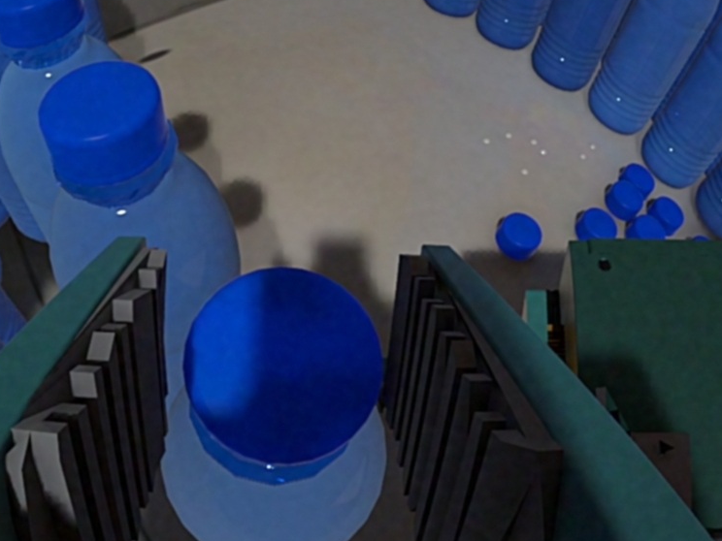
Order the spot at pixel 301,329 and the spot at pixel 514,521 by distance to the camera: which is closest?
The spot at pixel 514,521
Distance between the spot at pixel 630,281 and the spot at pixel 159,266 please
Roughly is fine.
Roughly 14 cm
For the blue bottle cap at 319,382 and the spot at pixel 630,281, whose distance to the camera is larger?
The spot at pixel 630,281
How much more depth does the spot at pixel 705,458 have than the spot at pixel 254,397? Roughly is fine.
Roughly 5 cm
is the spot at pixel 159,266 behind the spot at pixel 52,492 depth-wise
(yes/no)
Yes
